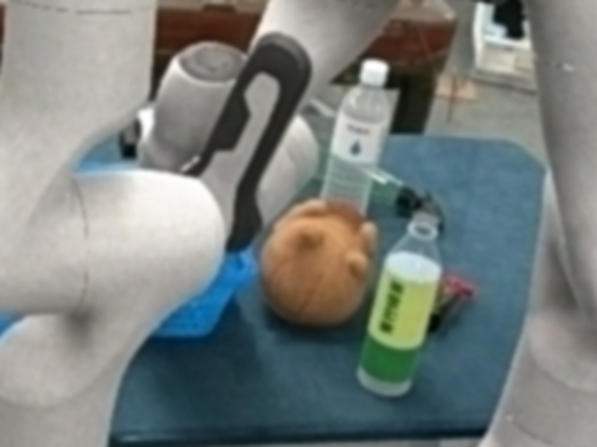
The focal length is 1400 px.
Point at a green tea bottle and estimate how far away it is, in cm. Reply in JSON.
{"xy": [409, 286], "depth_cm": 150.9}
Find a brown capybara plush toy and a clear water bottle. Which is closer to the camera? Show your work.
Brown capybara plush toy: at (304, 250), depth ≈ 162.6 cm
Clear water bottle: at (369, 99), depth ≈ 182.5 cm
Compare the depths: 162.6 < 182.5
Closer to the camera: brown capybara plush toy
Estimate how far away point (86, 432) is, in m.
1.142
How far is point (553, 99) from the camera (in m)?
1.138
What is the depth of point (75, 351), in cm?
111.5
